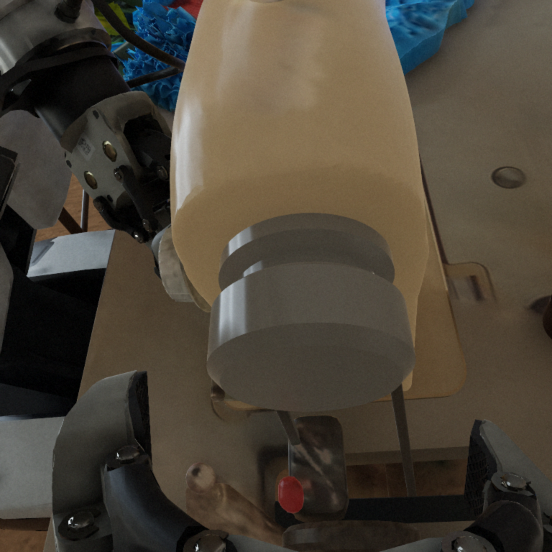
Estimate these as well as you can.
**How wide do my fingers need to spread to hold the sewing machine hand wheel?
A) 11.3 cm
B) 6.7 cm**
B) 6.7 cm

